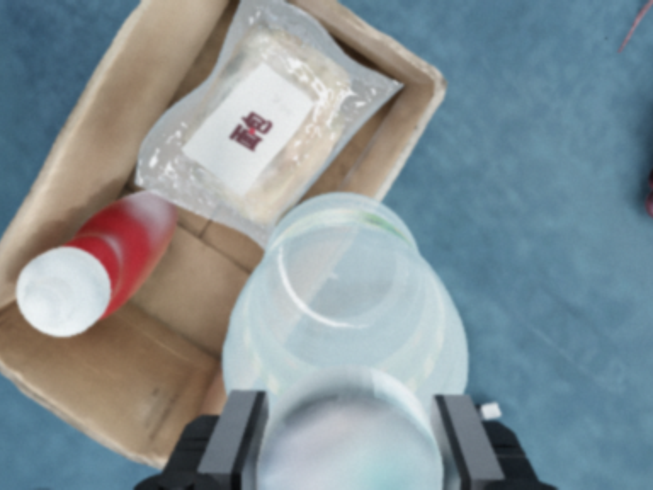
- How far off is the spot at pixel x=68, y=136 from whoever took this picture, in inches? Digits only.
= 15
- depth of the red bottle near x=138, y=228
Measure in inches. Digits only.
= 18
- What is the depth value of the spot at pixel x=565, y=196, in inches? Digits only.
= 21
- Is the separation between the bread near x=279, y=142 and the camera under 10 inches? Return a boolean.
= False
- In this picture, how far from the camera is the spot at pixel x=611, y=170, in inches? Digits only.
= 21
